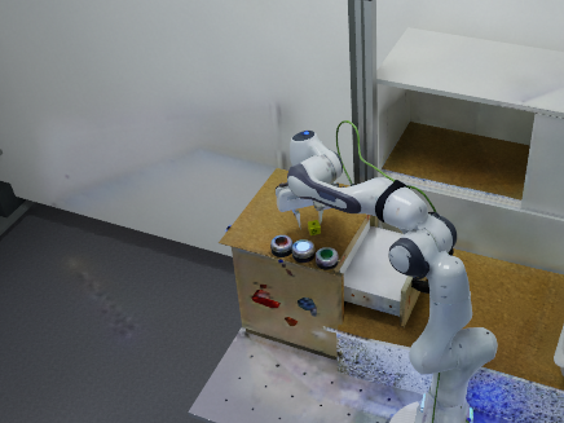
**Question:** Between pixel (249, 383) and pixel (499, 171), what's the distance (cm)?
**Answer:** 112

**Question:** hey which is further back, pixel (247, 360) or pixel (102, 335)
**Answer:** pixel (102, 335)

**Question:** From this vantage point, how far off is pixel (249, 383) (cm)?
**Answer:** 267

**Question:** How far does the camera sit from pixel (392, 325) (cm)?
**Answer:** 255

